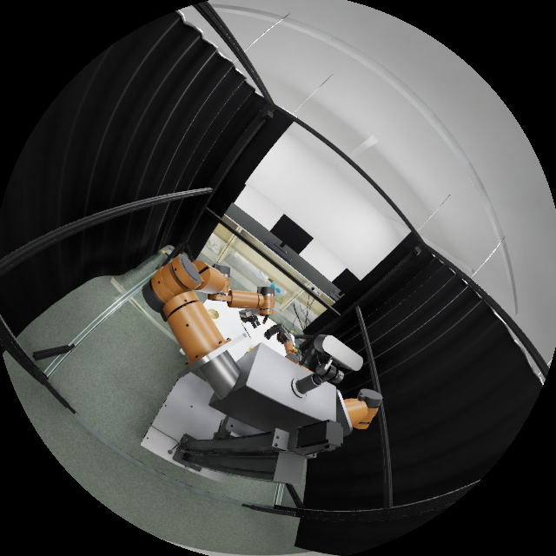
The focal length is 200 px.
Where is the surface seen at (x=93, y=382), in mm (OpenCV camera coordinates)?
(-1319, 748, 819)

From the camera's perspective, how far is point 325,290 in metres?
2.828

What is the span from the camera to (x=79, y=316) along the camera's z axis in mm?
1012

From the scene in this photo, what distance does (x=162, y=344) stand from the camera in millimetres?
1455

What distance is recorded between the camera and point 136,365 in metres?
1.172

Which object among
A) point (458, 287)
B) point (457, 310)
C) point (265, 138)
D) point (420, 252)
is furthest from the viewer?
point (420, 252)

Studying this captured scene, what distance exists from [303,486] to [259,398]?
1.829m

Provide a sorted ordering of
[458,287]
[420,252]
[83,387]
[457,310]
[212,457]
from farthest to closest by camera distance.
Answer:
1. [420,252]
2. [458,287]
3. [457,310]
4. [83,387]
5. [212,457]

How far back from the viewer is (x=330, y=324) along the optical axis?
2.302 m

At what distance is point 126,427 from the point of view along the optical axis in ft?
2.566

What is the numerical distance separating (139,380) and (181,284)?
3.973 ft

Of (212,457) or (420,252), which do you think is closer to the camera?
(212,457)

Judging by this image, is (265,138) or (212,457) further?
(265,138)

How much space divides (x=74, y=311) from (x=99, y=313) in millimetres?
251

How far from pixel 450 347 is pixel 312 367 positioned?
1695 millimetres

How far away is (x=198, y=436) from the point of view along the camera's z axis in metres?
0.816

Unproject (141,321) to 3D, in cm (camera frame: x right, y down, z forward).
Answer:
(-122.8, 39.4, 144.5)

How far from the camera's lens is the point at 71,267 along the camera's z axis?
3.069 feet

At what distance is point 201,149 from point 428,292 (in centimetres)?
255.8

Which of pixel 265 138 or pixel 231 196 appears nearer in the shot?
pixel 265 138

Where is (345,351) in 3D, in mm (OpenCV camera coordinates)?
(177, 193, 473)

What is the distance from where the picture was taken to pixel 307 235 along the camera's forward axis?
267.8 cm

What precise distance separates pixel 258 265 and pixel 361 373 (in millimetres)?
1920
